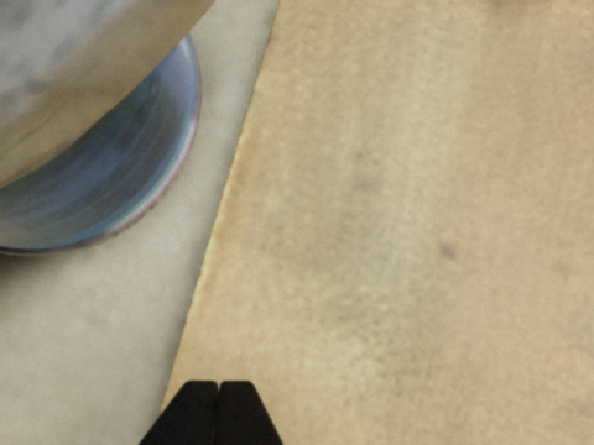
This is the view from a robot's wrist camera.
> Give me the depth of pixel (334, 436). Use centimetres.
13.7 centimeters
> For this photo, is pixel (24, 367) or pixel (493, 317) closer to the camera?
pixel (493, 317)
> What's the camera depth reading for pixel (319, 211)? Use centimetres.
14.5 centimeters
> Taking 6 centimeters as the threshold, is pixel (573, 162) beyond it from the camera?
yes
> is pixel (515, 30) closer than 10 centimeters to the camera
no
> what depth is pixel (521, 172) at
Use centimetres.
14.3 centimeters
